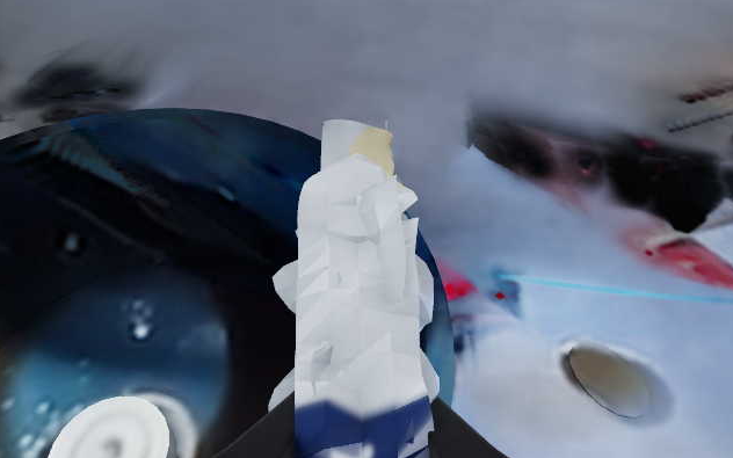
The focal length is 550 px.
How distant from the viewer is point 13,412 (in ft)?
0.716

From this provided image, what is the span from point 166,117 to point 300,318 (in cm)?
18.9

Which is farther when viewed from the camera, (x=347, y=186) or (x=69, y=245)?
(x=69, y=245)

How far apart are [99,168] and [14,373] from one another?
0.304ft

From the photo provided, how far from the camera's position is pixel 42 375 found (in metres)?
0.229

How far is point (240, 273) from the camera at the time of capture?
26.4 centimetres

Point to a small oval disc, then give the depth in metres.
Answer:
(612, 382), 0.237 metres

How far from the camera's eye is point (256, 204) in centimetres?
25.6

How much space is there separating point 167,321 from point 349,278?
0.628ft

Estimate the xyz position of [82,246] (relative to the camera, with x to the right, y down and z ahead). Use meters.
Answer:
(-0.131, 0.008, 0.256)

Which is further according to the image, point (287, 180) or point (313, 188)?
point (287, 180)

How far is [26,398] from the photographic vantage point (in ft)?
0.729

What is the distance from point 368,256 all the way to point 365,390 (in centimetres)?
2.0

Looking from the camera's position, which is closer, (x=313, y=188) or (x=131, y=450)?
(x=313, y=188)

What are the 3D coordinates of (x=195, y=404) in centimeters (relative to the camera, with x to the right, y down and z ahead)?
(-6.8, 7.0, 22.1)

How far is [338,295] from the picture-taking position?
0.251ft

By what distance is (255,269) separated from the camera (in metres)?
0.264

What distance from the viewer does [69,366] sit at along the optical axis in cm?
23.1
